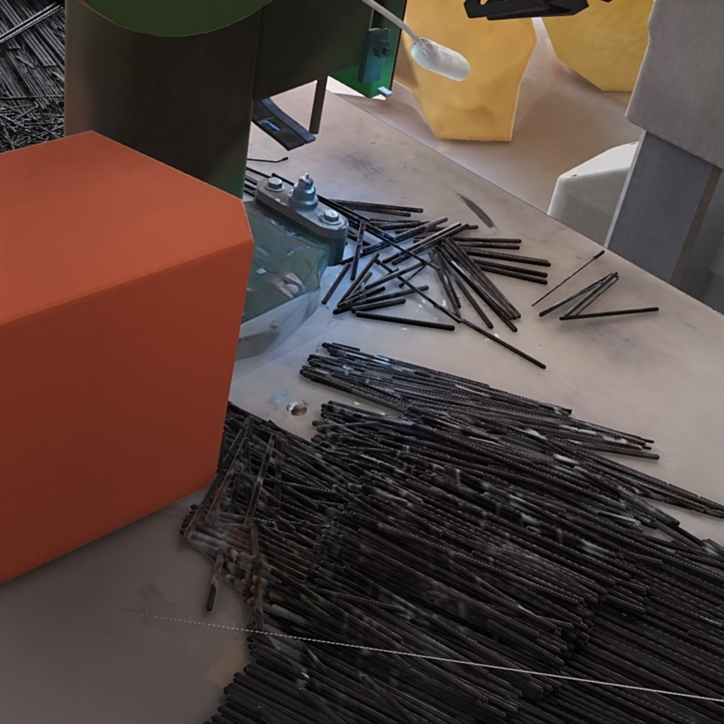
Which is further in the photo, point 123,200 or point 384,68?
point 384,68

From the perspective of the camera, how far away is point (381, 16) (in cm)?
93.5

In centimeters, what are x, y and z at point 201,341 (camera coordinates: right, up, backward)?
(-8.9, 1.1, -74.0)

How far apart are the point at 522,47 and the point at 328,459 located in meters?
1.999

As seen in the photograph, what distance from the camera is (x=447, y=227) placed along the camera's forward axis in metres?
1.126

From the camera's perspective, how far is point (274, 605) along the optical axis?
29.58 inches

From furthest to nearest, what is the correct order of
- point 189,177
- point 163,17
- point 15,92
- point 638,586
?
point 15,92 > point 638,586 > point 189,177 > point 163,17

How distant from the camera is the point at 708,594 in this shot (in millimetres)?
832

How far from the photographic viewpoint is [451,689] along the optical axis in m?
0.725

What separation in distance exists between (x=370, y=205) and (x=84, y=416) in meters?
0.469

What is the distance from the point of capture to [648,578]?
83.0 centimetres

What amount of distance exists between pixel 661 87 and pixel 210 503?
108.2cm

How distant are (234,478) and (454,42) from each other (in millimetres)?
1948

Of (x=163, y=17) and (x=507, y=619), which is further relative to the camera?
(x=507, y=619)

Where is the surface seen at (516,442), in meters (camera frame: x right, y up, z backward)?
(0.107, -0.055, -0.918)

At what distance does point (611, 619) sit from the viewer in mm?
797

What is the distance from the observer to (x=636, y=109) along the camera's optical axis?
172.5 cm
